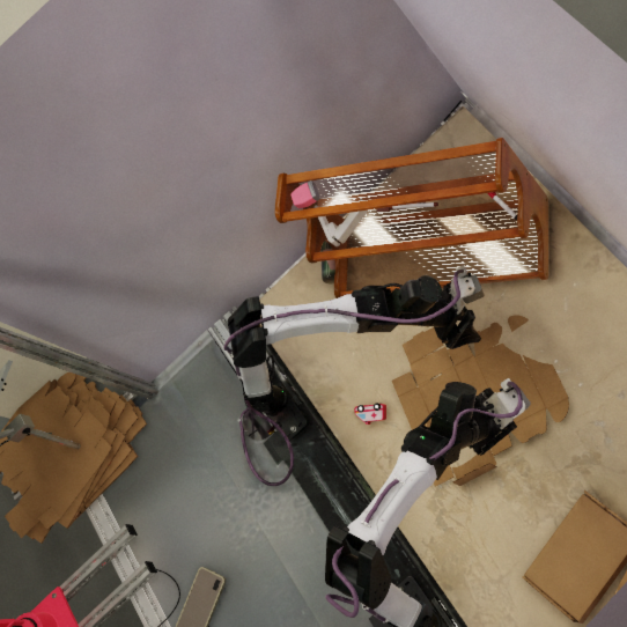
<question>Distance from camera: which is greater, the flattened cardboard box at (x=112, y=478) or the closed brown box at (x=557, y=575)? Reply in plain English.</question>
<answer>The flattened cardboard box, by depth.</answer>
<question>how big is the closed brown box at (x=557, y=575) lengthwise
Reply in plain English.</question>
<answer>close to 0.7 ft</answer>
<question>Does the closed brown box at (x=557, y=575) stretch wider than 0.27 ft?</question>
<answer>Yes</answer>
